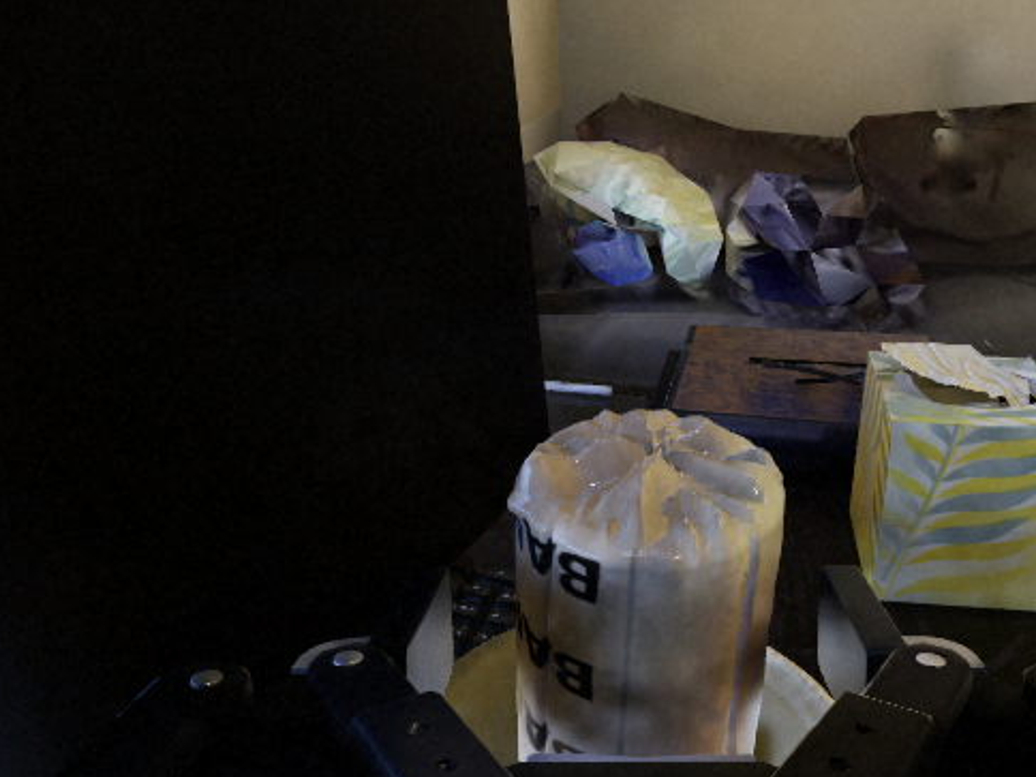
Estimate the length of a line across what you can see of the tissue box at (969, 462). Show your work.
Actual span ≈ 16.2 cm
Edge pixels: (953, 605), (982, 356)
Apparent span = √((982 − 953)² + (605 − 356)²) = 251 px
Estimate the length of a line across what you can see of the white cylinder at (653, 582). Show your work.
Actual span ≈ 4.6 cm
Edge pixels: (515, 586), (776, 579)
Apparent span = √((776 − 515)² + (586 − 579)²) = 261 px
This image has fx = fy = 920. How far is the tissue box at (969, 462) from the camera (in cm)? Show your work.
Distance = focal length × actual span ÷ apparent span = 920 × 16.2 ÷ 251 = 59.4 cm
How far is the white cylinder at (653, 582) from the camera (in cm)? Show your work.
Distance = focal length × actual span ÷ apparent span = 920 × 4.6 ÷ 261 = 16.2 cm
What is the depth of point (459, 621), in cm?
52.2
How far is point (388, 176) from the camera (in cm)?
39.7
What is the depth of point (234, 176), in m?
0.316
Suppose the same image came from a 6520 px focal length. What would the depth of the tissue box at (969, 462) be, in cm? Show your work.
Distance = focal length × actual span ÷ apparent span = 6520 × 16.2 ÷ 251 = 420.8 cm
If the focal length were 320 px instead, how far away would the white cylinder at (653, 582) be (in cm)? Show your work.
Distance = focal length × actual span ÷ apparent span = 320 × 4.6 ÷ 261 = 5.6 cm
